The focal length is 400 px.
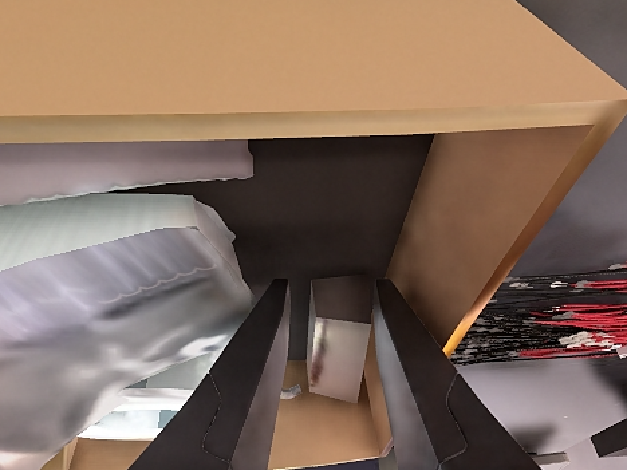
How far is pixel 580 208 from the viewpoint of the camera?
0.133m

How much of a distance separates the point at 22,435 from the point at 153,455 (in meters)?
0.042

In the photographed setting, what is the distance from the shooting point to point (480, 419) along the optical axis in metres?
0.071

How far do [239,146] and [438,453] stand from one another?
67mm

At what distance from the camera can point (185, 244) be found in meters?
0.085

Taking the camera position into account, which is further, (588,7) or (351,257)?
(351,257)

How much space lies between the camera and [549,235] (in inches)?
5.69

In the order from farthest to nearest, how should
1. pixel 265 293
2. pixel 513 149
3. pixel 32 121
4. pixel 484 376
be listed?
pixel 484 376 → pixel 265 293 → pixel 513 149 → pixel 32 121

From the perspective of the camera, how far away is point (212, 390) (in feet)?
0.257

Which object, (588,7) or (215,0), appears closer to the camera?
(215,0)

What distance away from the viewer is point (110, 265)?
0.258ft

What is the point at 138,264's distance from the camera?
0.081 m

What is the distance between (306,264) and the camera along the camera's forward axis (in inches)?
4.82

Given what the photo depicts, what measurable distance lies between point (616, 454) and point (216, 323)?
735 millimetres

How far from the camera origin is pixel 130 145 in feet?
0.243

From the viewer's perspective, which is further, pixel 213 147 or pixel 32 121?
pixel 213 147

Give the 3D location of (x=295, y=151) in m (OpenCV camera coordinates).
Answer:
(-0.004, -0.018, 0.087)

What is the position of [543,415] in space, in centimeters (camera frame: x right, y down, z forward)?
(21.0, 16.4, 36.7)

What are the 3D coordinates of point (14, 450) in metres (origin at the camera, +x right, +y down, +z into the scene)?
(-0.063, 0.045, 0.090)

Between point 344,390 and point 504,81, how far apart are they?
146 mm

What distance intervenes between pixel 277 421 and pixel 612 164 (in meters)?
0.154

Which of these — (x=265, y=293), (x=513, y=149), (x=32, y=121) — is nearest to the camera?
(x=32, y=121)

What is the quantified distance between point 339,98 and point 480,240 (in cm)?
4.4
